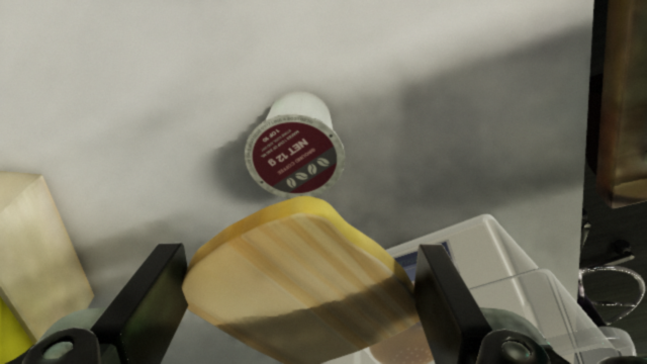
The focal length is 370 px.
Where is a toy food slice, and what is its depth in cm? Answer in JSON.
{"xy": [250, 275], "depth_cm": 10.5}
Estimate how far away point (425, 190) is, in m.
0.251
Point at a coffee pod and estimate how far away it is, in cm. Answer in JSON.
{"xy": [311, 149], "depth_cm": 17.9}
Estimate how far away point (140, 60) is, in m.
0.200
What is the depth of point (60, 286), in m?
0.272
